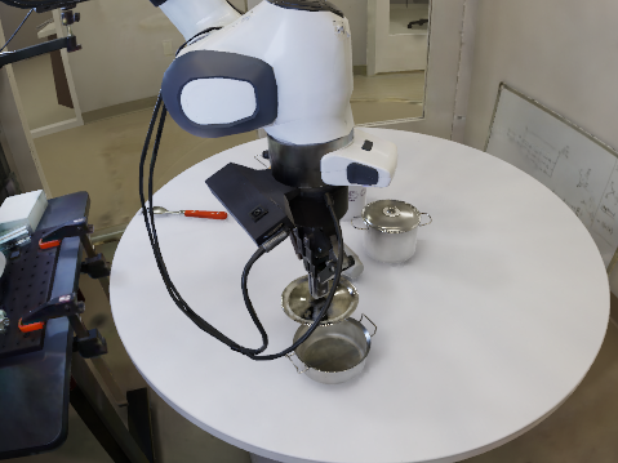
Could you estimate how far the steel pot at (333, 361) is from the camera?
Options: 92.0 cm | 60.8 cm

60.8 cm

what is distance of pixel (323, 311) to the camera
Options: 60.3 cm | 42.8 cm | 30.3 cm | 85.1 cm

42.8 cm

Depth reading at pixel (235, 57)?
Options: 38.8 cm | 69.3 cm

38.8 cm

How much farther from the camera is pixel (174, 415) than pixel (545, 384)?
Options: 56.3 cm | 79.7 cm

79.7 cm

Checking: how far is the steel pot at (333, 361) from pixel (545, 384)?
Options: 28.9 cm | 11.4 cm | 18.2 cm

28.9 cm

